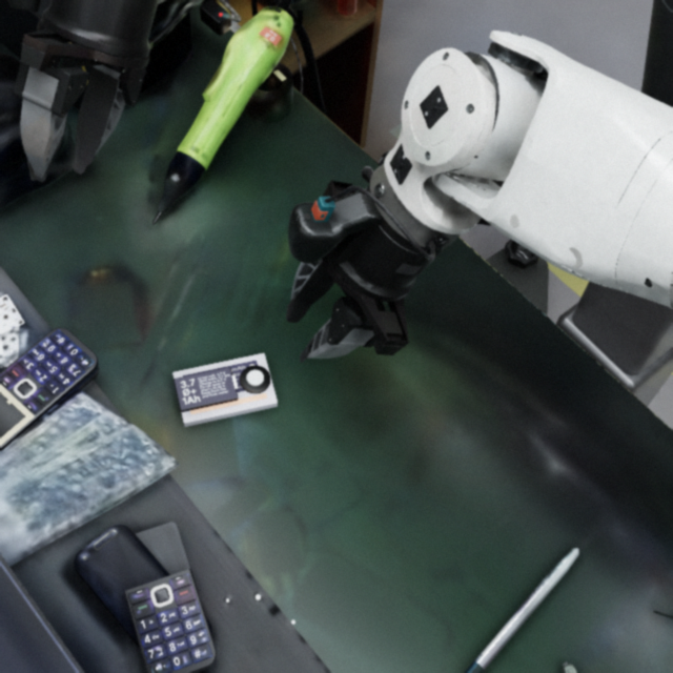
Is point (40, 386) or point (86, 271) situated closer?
point (40, 386)

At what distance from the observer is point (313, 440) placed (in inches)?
37.01

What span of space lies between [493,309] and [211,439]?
11.57 inches

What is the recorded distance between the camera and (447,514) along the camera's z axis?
91.4cm

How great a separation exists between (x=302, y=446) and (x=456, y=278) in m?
0.231

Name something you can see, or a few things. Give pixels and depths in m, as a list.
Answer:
- green electric screwdriver (251,51): 1.037 m
- bubble wrap bag (67,460): 0.866 m
- keypad phone (40,370): 0.905 m
- phone battery (218,386): 0.944 m
- flat white box (227,411): 0.939 m

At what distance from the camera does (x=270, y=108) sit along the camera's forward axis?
108.9 cm

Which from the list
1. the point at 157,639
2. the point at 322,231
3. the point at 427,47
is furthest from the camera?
the point at 427,47

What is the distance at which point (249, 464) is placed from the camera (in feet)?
3.037

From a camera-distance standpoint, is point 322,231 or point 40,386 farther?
point 40,386

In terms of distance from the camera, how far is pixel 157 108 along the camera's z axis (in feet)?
3.644

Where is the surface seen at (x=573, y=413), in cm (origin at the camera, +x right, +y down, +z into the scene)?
(21.4, 7.0, 96.7)

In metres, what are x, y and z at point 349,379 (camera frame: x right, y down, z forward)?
(0.012, 0.039, 0.971)

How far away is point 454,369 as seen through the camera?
3.221 feet

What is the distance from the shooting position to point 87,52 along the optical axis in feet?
2.388

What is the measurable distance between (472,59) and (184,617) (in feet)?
1.512

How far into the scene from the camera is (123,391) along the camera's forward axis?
952 millimetres

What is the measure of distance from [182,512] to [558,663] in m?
0.327
